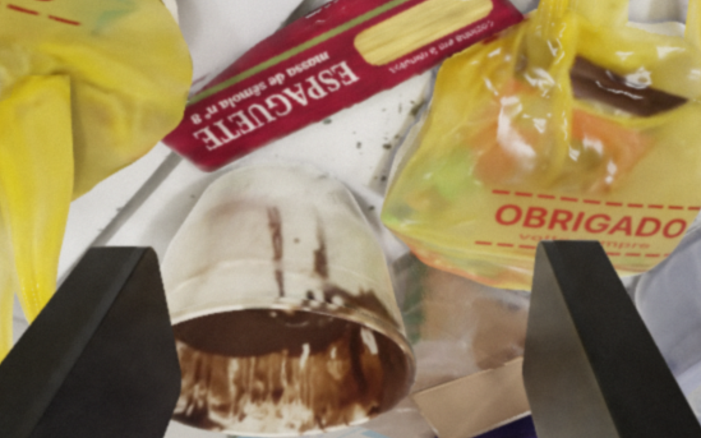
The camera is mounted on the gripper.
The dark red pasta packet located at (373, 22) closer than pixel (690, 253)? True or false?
True.

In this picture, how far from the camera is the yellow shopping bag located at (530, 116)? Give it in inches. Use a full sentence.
From where the picture was taken, the yellow shopping bag located at (530, 116) is about 17 inches away.

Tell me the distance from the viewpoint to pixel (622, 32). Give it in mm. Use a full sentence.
The distance from the camera to pixel (622, 32) is 435 millimeters.

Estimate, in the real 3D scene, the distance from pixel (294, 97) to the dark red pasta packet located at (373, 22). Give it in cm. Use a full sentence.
The 3D distance between pixel (294, 97) and the dark red pasta packet located at (373, 22) comes to 8 centimeters.

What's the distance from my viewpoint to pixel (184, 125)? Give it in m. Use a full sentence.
The distance between the lens and pixel (184, 125) is 0.49 meters.

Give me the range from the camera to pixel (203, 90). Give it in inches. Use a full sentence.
Seen from the camera, pixel (203, 90) lies at a depth of 19 inches.

